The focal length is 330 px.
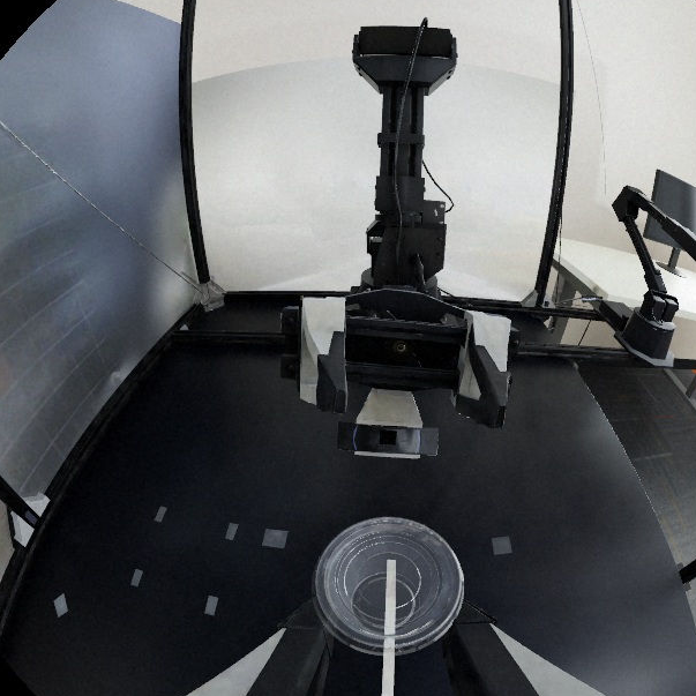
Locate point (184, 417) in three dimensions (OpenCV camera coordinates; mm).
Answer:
(-230, 94, 416)

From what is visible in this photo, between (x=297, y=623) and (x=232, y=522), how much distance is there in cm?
25.9

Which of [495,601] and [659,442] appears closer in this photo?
[495,601]

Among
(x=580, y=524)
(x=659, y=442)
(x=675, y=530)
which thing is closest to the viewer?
(x=580, y=524)

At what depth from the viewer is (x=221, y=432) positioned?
394 millimetres

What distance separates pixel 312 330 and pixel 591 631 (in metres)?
0.347

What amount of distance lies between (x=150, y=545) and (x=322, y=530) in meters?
0.185

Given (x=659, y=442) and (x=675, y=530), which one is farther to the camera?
(x=659, y=442)

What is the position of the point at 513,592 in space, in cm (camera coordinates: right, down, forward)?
(14.1, 21.8, 21.0)

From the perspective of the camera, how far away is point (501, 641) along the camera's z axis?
0.056m

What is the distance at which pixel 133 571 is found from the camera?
229mm

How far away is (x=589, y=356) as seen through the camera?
490 millimetres

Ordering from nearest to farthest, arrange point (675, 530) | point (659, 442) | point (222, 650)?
point (222, 650) → point (675, 530) → point (659, 442)

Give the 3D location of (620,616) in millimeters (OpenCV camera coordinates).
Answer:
(245, 251, 155)

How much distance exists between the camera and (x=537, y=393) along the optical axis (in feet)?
1.411

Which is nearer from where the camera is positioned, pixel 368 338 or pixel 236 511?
pixel 368 338

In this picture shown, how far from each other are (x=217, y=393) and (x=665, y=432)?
202.1 cm

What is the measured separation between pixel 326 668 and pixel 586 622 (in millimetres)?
276

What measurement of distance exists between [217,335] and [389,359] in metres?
0.414

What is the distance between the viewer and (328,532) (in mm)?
282

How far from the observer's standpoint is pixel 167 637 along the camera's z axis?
18.0 centimetres

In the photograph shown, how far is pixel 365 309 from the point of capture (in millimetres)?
222

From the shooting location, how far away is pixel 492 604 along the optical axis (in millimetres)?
205
